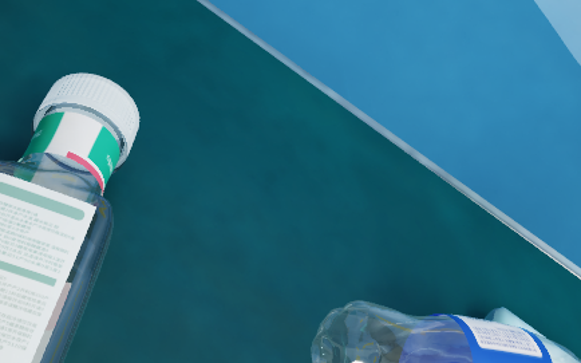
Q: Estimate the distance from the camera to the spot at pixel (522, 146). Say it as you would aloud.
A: Forty-eight centimetres
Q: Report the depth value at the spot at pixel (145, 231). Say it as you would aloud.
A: Thirty-four centimetres
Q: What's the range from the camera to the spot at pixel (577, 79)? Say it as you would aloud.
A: Forty-four centimetres
